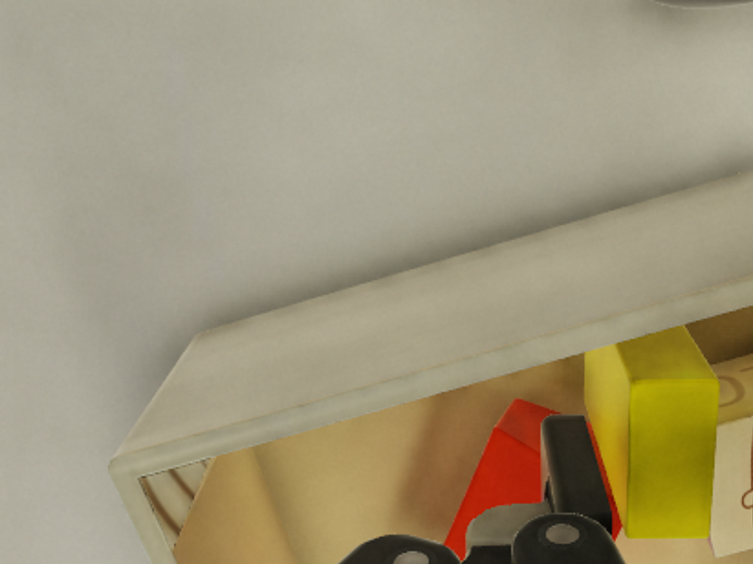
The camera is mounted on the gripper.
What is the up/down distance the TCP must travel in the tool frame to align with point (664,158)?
The TCP, moving up or down in the tool frame to center on point (664,158), needs to go 40 mm up.
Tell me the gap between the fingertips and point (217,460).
The straight-line distance between the gripper tips and point (217,460) is 92 mm.
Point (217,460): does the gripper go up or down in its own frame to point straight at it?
In the gripper's own frame, the vertical direction toward point (217,460) is down.
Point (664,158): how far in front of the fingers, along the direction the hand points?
Along the gripper's pointing direction, point (664,158) lies ahead of the fingertips by 62 mm.
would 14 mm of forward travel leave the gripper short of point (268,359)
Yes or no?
Yes
